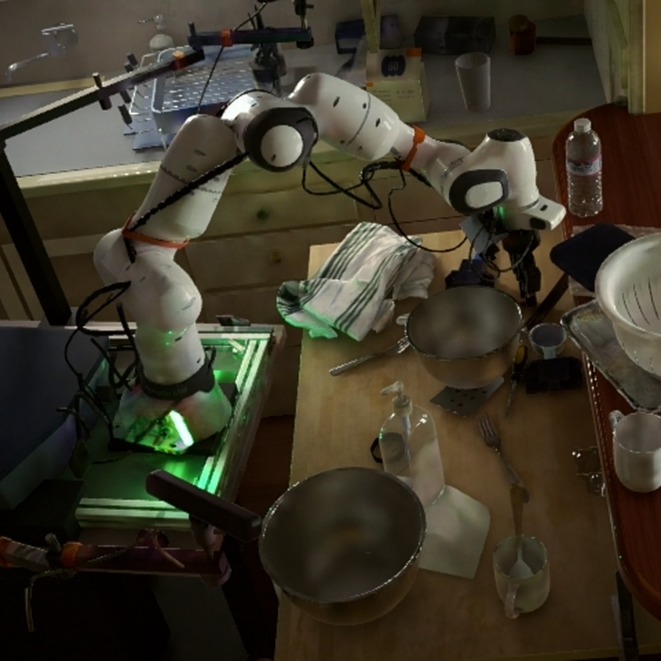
The width across the metal bowl seen at (357, 512) works out to 0.8 feet.
Weighing the measuring scoop against the clear pump bottle seen at (398, 433) for camera distance, the nearer is the clear pump bottle.
Taking depth into account, the measuring scoop seen at (572, 379) and the plastic bottle seen at (590, 205) are 1.1 feet apart.
